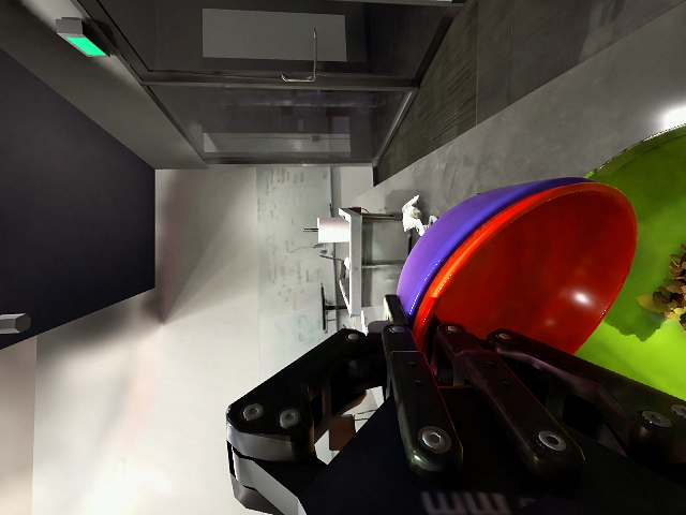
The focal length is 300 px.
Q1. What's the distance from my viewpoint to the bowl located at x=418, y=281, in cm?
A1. ~13.6 cm

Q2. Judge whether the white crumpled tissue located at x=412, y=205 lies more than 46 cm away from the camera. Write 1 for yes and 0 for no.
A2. 1

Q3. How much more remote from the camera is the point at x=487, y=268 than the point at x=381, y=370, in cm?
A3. ~7.5 cm

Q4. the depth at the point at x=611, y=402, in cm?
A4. ~8.4 cm

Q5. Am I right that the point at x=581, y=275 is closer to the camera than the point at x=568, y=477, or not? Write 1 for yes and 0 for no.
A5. 0

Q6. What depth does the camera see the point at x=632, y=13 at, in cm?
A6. ~108.4 cm

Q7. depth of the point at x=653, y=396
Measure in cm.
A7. ~8.5 cm

